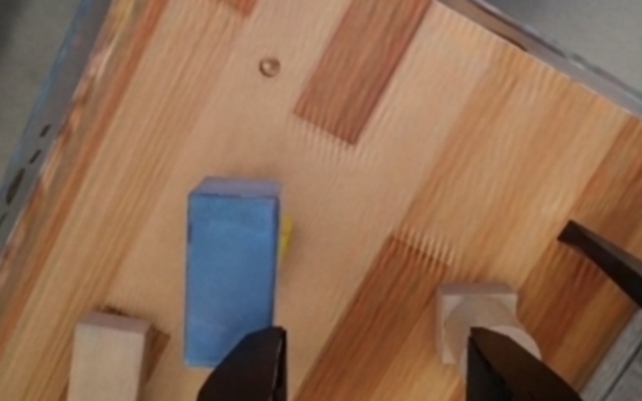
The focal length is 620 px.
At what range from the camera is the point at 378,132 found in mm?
250

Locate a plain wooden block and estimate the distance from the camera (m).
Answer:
[117, 349], 0.252 m

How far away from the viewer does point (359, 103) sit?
0.247 meters

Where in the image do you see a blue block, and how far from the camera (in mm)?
(219, 296), 202 mm

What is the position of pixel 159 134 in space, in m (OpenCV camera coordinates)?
(-0.065, -0.027, 0.249)

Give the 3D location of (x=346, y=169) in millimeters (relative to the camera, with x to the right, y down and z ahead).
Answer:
(11, -13, 253)

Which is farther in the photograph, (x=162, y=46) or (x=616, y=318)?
(x=616, y=318)

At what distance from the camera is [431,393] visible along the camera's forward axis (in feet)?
0.903

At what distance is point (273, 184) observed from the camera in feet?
0.699

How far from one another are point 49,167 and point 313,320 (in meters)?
0.127

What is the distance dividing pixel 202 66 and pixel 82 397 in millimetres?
145

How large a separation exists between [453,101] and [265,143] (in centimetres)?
7.8

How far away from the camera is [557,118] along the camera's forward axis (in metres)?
0.249

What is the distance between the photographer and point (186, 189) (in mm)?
254

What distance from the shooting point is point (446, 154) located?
0.252 meters

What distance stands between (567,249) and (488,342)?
113mm

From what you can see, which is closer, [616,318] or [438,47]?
[438,47]

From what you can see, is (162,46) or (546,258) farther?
(546,258)

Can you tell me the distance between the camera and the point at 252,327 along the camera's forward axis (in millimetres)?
204
